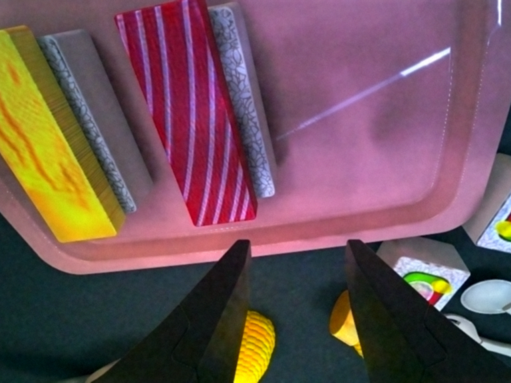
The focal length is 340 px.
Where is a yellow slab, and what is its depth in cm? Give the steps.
Pixel: (27, 143)
Endpoints: (0, 153), (74, 115)
Span in the image = sqrt((74 - 0)**2 + (153 - 115)**2) = 83 px
Real span ~ 2.8 cm
Depth = focal length * real span / span in the image = 340 * 2.8 / 83 = 11.5 cm
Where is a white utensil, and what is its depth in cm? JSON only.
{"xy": [478, 293], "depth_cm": 19.2}
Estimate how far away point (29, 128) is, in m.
0.111
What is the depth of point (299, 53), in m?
0.127
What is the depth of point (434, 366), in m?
0.060
